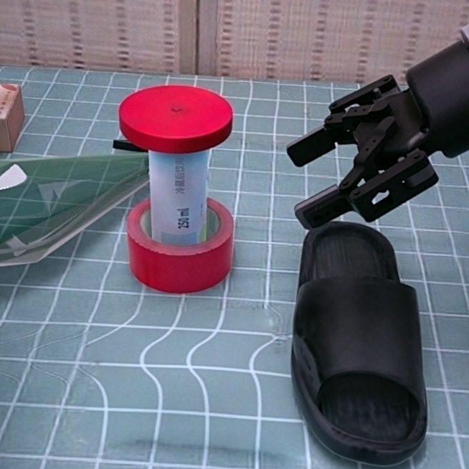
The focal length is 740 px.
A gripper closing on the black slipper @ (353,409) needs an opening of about 10.4 centimetres.
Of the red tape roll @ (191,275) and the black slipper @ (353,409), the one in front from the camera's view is the black slipper.
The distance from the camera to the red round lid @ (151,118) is 61.7 centimetres.
